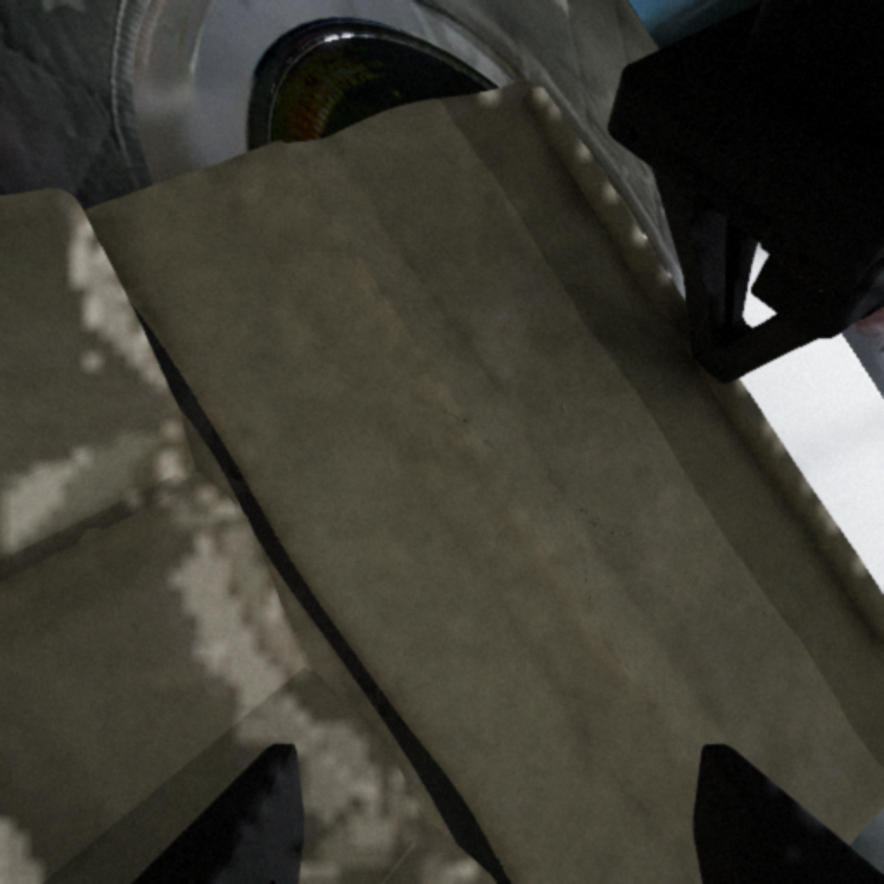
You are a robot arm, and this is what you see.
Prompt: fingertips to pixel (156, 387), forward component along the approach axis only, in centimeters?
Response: approx. 10.2 cm

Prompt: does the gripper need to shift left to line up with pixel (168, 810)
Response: yes

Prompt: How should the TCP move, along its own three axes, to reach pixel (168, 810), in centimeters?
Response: left by 6.0 cm; down by 5.1 cm; forward by 4.2 cm

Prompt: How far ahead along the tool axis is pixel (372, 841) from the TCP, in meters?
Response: approx. 0.058 m

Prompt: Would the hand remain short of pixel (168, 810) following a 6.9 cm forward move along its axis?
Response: no

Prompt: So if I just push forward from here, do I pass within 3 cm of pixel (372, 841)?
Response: no

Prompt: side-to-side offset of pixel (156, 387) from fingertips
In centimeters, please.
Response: left by 7.4 cm

